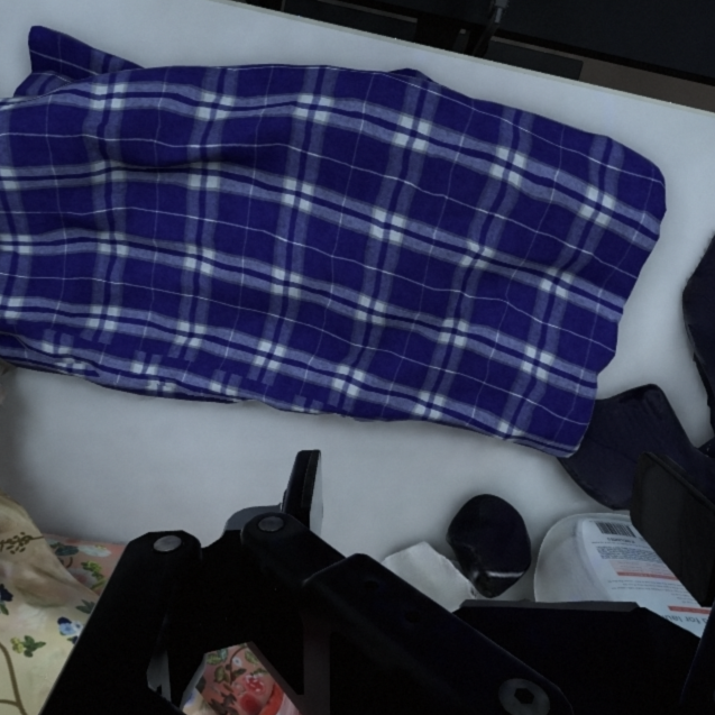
the black sock located at (x=475, y=530) to the blue plaid garment located at (x=455, y=285) straight line (centimetres): 22
estimated depth of the black sock located at (x=475, y=530) (centimetres): 49
the blue plaid garment located at (x=455, y=285) distance from viewpoint (centimetres): 45
depth to point (x=354, y=318) (centimetres): 45
camera range to point (x=212, y=614) (centimetres): 10
camera-to-point (x=109, y=37) distance (centimetres): 43
point (x=18, y=54) z-depth (centimetres): 43
